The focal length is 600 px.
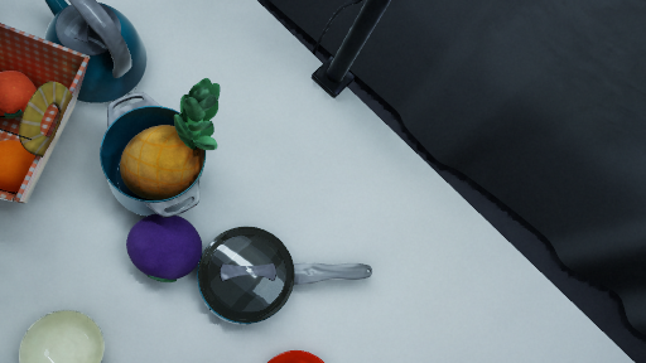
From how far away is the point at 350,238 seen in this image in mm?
766

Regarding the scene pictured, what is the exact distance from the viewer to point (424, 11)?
4.324 ft

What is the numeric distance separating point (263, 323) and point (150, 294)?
0.135 metres

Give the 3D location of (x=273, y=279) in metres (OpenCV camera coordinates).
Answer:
(-0.058, 0.113, 0.691)

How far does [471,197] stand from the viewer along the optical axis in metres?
1.696

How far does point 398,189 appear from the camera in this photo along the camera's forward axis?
31.61 inches

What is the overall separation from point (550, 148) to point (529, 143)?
50mm

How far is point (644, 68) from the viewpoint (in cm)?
104.2

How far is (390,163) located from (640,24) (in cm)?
51.0

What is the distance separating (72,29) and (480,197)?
1274mm

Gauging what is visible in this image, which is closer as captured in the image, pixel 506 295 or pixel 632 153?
pixel 506 295

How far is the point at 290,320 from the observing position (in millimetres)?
718

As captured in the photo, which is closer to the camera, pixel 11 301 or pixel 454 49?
pixel 11 301

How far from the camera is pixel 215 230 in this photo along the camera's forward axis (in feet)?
2.397

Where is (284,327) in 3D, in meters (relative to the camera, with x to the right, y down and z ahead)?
(-0.046, 0.174, 0.714)

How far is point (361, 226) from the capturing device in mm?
775

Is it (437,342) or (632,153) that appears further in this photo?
(632,153)
